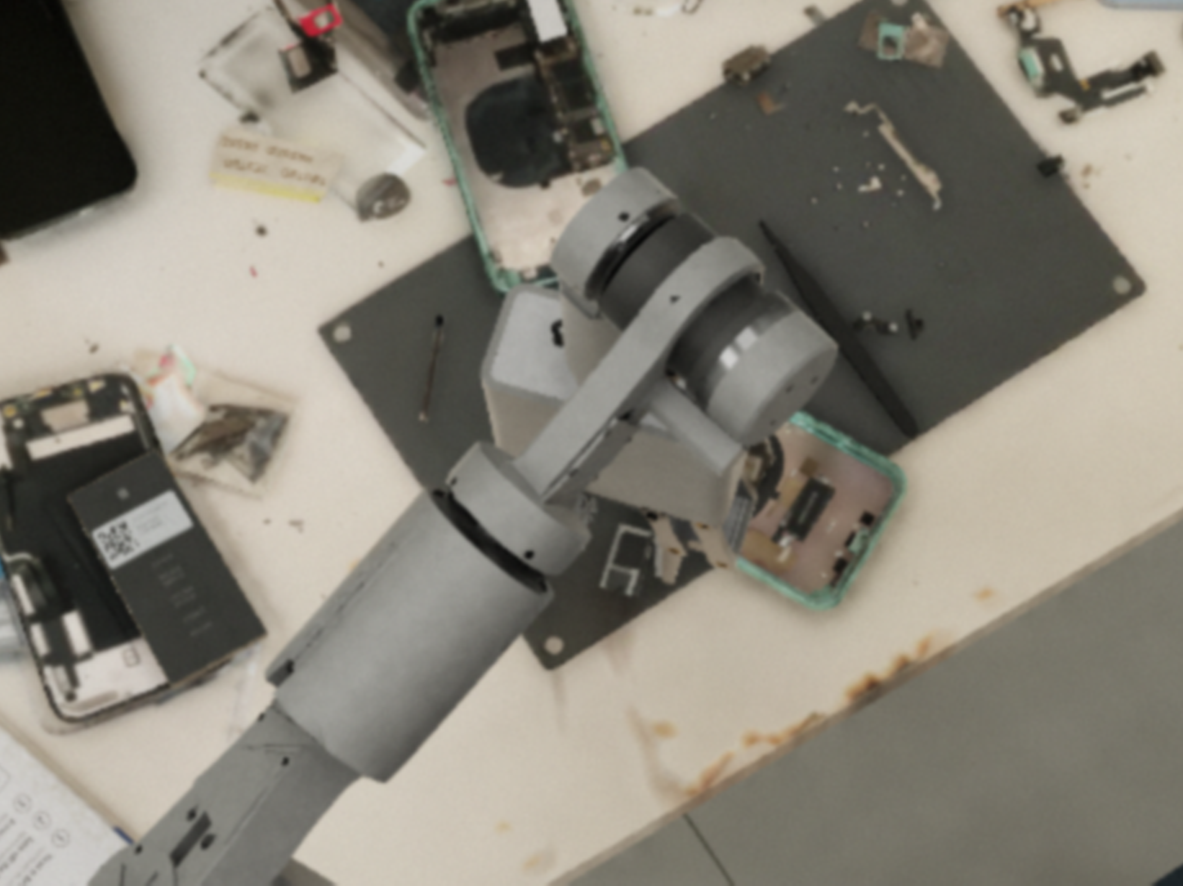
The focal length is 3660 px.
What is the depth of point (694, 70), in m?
1.661
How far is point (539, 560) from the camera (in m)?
1.210
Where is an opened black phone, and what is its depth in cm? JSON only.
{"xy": [91, 650], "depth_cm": 155.6}
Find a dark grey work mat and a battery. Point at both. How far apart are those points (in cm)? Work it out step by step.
Dark grey work mat: pixel (784, 132), depth ~ 164.4 cm
Battery: pixel (176, 547), depth ~ 156.6 cm
Difference in the image plane ~ 32.2 cm
Depth difference = 164.4 - 156.6 = 7.8 cm
Straight-line distance = sqrt(difference in the image plane**2 + depth difference**2) = sqrt(32.2**2 + 7.8**2) = 33.1 cm
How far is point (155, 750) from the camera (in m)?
1.550
